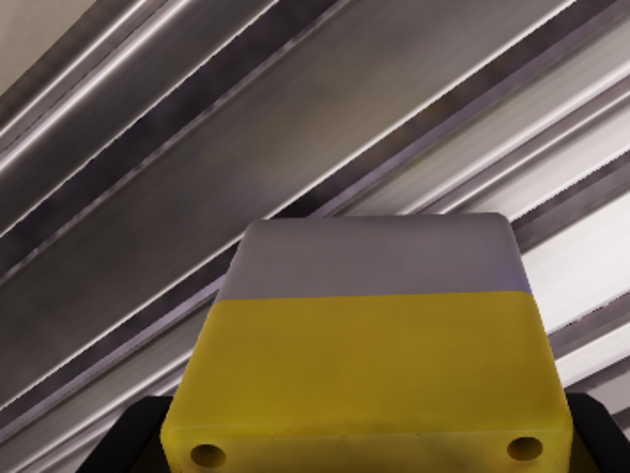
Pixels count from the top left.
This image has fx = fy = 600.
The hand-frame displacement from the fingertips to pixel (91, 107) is seven centimetres left, seven centimetres up and two centimetres forward.
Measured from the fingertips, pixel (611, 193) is eight centimetres away.
